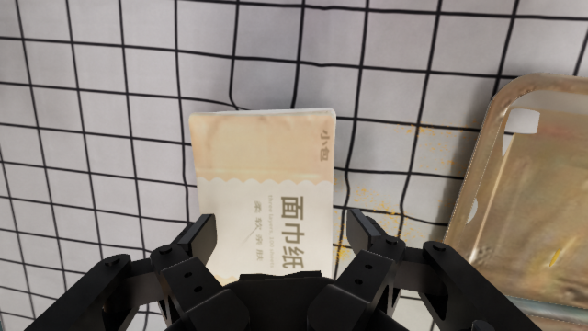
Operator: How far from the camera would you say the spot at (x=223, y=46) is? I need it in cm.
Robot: 17.6 centimetres.
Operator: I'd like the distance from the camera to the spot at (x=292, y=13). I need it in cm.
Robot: 16.5 centimetres.
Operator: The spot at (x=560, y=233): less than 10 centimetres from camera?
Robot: No.
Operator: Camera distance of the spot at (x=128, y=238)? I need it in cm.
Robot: 22.6 centimetres.
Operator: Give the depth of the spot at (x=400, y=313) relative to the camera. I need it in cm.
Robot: 20.7 centimetres.
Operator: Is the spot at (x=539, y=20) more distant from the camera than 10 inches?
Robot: No.
